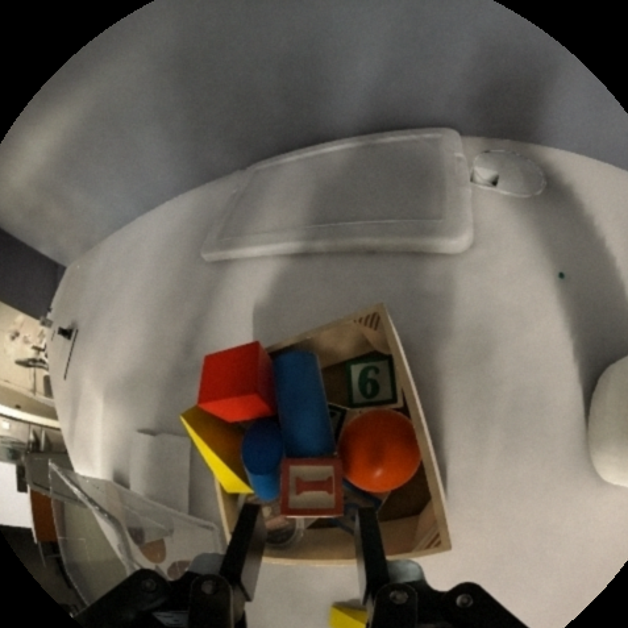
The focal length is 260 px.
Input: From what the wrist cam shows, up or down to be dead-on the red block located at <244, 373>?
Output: Up
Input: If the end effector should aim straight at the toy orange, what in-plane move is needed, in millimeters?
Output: 25mm to the right / 16mm up
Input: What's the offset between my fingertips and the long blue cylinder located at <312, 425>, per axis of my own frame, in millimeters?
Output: 0mm to the right / 23mm up / 43mm forward
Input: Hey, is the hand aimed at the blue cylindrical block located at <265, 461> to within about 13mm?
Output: No
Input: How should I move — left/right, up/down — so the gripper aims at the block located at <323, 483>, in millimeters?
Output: 5mm to the right / 2mm up
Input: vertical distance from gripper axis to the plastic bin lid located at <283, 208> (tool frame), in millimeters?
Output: 195mm up
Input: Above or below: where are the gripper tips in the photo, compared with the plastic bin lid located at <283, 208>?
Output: Below
